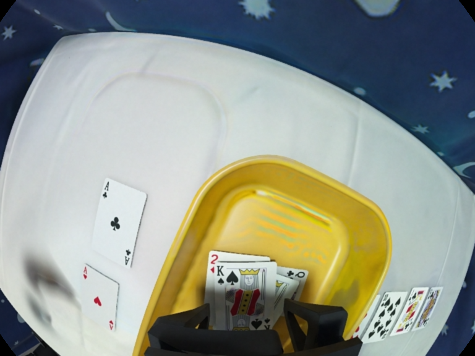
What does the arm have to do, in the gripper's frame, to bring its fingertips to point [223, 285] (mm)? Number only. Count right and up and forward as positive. [-22, 22, 5]
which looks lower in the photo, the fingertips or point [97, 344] point [97, 344]
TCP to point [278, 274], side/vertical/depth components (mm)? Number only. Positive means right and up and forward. [30, 29, 14]
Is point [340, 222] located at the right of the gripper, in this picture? yes
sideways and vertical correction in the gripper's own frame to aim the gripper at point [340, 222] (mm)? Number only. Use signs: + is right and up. [93, 77]
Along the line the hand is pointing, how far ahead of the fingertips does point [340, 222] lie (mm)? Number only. 11
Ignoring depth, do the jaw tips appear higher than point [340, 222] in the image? no
